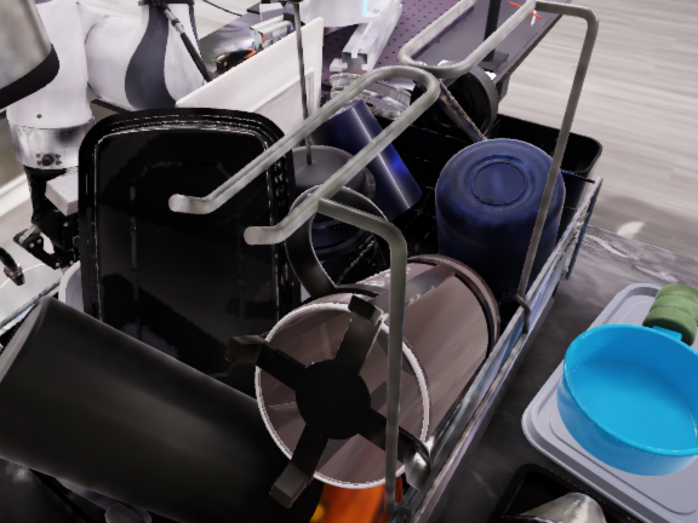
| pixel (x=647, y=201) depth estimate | 2059 mm |
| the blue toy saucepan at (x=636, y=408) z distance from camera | 492 mm |
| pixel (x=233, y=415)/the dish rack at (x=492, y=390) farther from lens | The dish rack at (x=492, y=390) |
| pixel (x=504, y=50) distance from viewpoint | 1091 mm |
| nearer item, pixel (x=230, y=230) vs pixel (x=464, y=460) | Pixel (x=230, y=230) |
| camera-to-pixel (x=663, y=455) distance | 416 mm |
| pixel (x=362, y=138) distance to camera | 500 mm |
